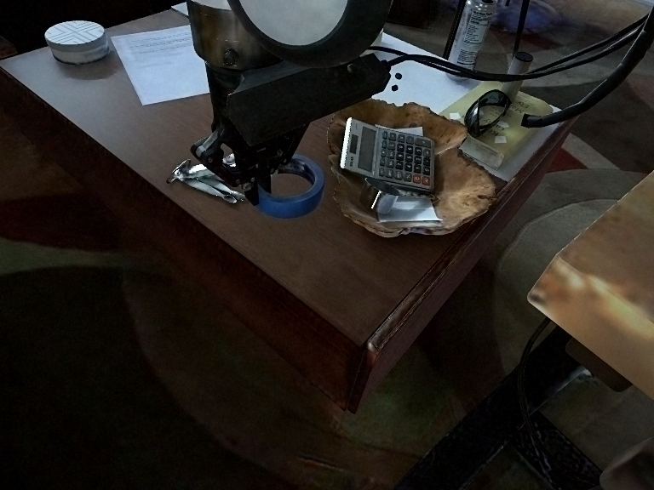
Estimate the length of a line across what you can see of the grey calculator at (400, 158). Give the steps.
Actual size: about 14.3 cm
Edge pixels: (343, 144), (434, 167)
Size in the image = sqrt((434 - 343)^2 + (167 - 144)^2) = 94 px
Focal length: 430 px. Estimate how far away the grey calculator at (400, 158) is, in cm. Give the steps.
Depth = focal length * actual size / size in the image = 430 * 14.3 / 94 = 65.4 cm
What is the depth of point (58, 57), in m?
0.822
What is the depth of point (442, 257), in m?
0.572
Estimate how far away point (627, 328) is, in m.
0.184
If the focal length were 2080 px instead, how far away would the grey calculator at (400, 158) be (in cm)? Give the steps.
Depth = focal length * actual size / size in the image = 2080 * 14.3 / 94 = 316.4 cm
